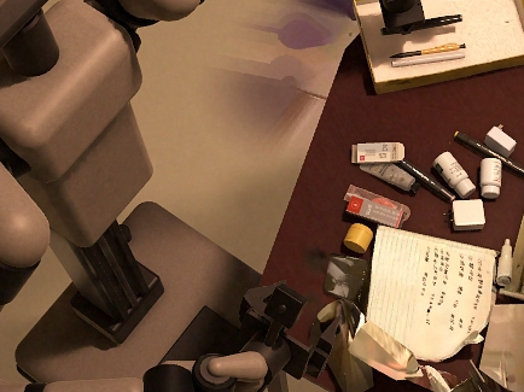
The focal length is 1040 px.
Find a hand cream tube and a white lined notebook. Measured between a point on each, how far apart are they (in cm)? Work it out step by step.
Hand cream tube: pixel (395, 173), depth ≈ 172.5 cm
White lined notebook: pixel (459, 279), depth ≈ 166.0 cm
Offset in the image plane ≈ 19.6 cm
Depth offset = 172.5 - 166.0 = 6.5 cm
Straight-line distance = √(offset in the image plane² + depth offset²) = √(19.6² + 6.5²) = 20.6 cm
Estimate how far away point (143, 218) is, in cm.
237.0
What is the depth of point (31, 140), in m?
1.179
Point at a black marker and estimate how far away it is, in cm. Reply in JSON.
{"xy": [428, 24], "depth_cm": 182.4}
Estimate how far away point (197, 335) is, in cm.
224.6
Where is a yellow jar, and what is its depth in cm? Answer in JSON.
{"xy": [361, 241], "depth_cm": 165.9}
